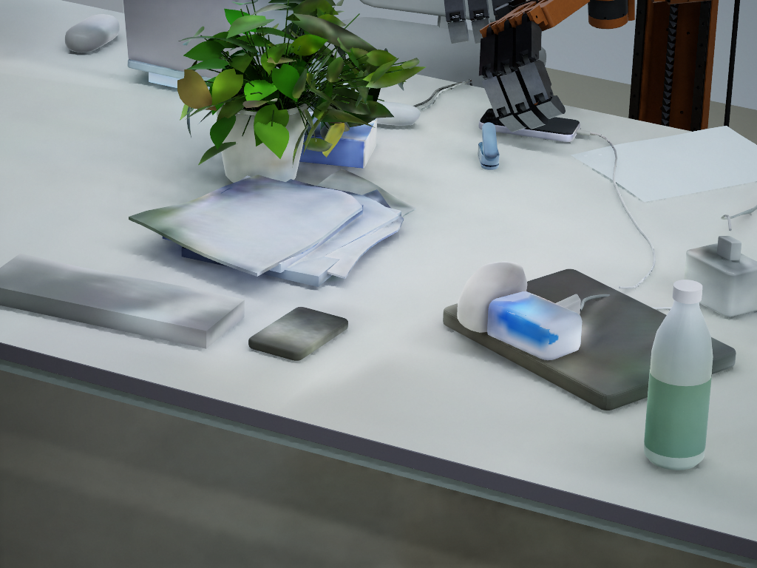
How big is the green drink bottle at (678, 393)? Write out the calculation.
Physical span ≈ 21.7 cm
Edges: (672, 469), (686, 304)
Apparent span = sqrt((686 - 672)^2 + (469 - 304)^2) = 166 px
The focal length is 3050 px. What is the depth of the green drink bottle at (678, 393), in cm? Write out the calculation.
Distance from the camera = focal length * physical span / apparent span = 3050 * 21.7 / 166 = 398.7 cm
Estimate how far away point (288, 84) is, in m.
4.496
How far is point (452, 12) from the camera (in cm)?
502.0
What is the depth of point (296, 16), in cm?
459.7
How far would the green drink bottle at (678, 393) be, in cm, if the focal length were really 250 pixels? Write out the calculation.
Distance from the camera = focal length * physical span / apparent span = 250 * 21.7 / 166 = 32.7 cm
